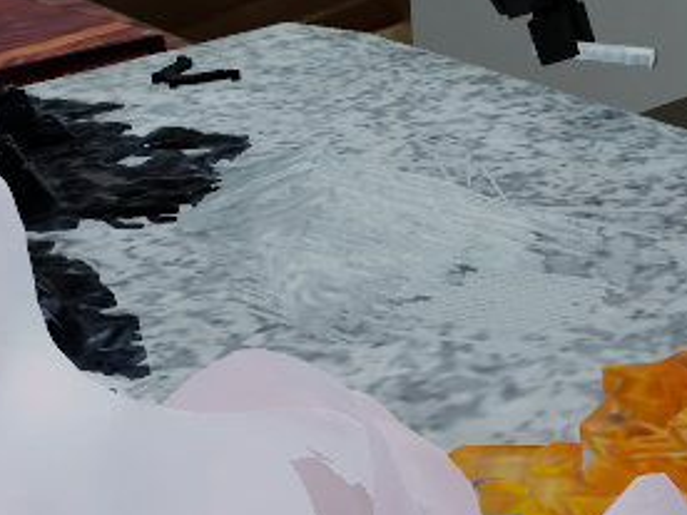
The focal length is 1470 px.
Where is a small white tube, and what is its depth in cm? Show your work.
Position in the image: (635, 60)
Edges: (580, 51), (656, 59)
Size in pixels = √((656 − 580)² + (59 − 51)²) = 76 px
Physical size ≈ 3.2 cm
Distance from the camera = focal length × physical size / size in pixels = 1470 × 3.2 / 76 = 61.9 cm
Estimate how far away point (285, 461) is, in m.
0.174
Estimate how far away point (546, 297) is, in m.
0.480
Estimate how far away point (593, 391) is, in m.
0.420
